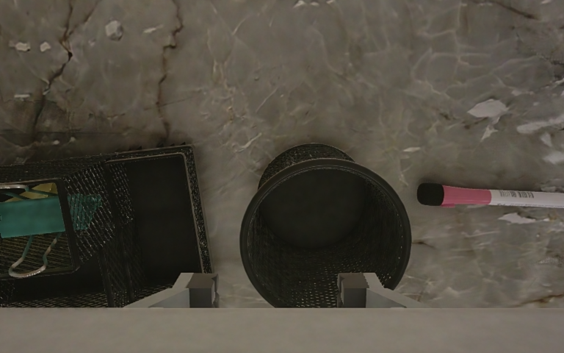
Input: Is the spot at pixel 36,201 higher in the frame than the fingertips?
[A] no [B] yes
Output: [B]
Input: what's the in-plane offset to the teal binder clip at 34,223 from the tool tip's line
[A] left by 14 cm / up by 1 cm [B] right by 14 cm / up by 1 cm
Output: [A]
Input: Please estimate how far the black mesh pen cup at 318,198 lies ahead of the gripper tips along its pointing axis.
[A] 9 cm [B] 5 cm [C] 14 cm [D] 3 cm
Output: [C]
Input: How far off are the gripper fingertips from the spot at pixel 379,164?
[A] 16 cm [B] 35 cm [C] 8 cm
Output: [A]
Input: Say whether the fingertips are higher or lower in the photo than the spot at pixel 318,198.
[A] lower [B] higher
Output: [A]
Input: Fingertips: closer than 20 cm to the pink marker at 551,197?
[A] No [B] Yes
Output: [A]
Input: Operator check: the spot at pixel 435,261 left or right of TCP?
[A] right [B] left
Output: [A]
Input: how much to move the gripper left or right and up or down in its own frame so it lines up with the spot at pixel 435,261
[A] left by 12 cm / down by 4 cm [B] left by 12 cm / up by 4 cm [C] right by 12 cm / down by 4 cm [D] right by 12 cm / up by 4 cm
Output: [C]
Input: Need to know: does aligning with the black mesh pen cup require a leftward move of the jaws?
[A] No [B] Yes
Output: [A]
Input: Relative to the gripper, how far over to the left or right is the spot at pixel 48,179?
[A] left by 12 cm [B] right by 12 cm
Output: [A]
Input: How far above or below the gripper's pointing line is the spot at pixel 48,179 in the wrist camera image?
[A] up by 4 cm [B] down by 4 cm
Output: [A]
